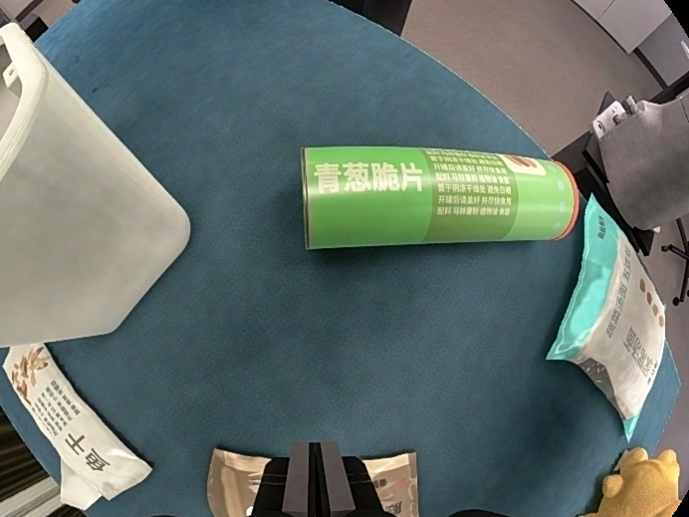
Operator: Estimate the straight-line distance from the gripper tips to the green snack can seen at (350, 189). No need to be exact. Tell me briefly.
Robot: Close to 5 in.
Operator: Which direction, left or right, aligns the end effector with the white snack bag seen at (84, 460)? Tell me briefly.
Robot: I'd say left.
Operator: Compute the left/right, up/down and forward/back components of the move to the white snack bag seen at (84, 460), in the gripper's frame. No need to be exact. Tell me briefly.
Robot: Shift 8 in left, 4 in down and 4 in forward.
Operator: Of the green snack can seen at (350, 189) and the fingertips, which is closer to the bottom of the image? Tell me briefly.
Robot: The fingertips are closer to the bottom edge than the green snack can seen at (350, 189).
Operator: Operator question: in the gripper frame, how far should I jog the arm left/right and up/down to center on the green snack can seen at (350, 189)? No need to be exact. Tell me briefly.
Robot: Move 1 in right and 4 in up.
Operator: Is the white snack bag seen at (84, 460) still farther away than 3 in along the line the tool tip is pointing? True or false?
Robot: True
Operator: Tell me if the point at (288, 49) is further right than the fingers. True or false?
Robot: False
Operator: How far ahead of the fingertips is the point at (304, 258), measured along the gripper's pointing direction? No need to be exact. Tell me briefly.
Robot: I'd say 5 in.
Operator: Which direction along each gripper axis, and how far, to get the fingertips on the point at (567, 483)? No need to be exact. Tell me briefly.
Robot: 11 in right, 6 in down and 5 in forward.
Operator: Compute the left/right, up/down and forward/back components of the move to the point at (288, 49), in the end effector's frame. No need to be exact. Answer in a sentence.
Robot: Move the gripper 1 in left, 12 in up and 6 in forward.
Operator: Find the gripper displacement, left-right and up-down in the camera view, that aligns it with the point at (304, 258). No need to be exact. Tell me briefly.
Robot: It needs 0 in left and 3 in up.
